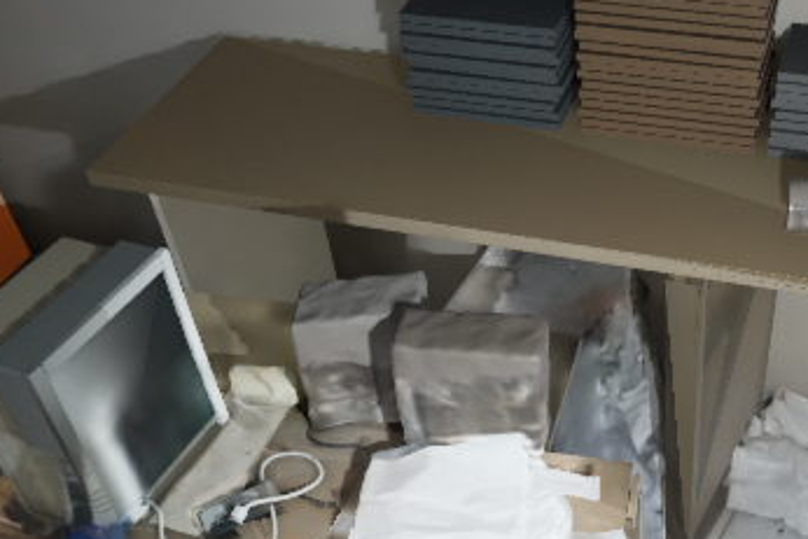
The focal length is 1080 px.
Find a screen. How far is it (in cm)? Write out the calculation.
Position in the image: (99, 418)
Edge pixels: (29, 264), (161, 492)
Apparent size = √((161 - 29)² + (492 - 264)²) = 263 px
Actual size ≈ 47.9 cm
Depth = focal length × actual size / apparent size = 1080 × 47.9 / 263 = 196.7 cm
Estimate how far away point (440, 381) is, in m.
1.927
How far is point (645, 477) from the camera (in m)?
3.233
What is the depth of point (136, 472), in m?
1.996
